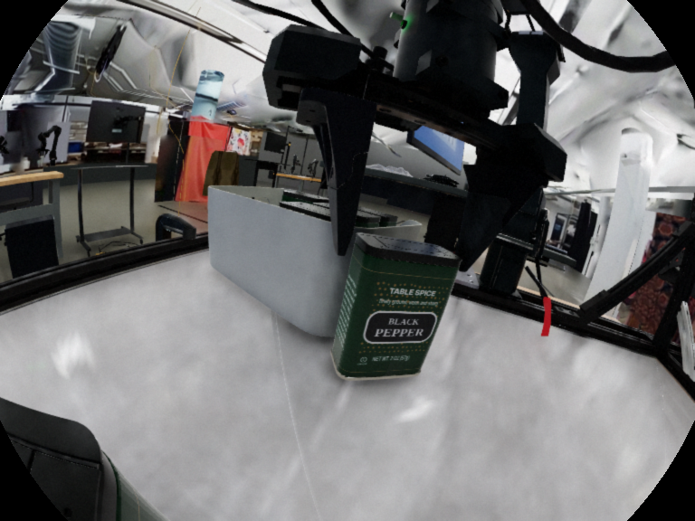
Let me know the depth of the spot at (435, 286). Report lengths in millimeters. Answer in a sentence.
The camera is 135 mm from the spot at (435, 286).
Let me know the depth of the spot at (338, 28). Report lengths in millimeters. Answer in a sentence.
The camera is 151 mm from the spot at (338, 28).
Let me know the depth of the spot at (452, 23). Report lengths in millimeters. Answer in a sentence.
The camera is 83 mm from the spot at (452, 23).
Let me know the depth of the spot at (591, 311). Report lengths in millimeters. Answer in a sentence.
The camera is 243 mm from the spot at (591, 311).
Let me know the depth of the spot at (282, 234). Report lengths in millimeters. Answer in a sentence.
The camera is 174 mm from the spot at (282, 234).
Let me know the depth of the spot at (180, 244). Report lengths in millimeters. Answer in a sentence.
The camera is 260 mm from the spot at (180, 244).
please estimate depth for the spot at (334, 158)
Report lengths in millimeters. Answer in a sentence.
It's about 99 mm away.
